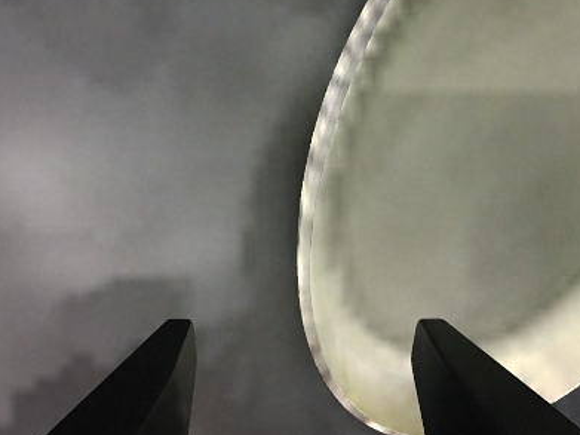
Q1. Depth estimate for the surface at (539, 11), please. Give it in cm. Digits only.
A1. 13.4

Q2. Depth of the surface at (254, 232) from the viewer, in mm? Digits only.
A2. 128

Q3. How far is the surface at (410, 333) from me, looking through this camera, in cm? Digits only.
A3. 17.0

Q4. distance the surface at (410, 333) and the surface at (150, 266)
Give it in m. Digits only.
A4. 0.098

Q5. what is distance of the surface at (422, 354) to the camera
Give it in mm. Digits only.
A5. 78

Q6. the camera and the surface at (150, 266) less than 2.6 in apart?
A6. No

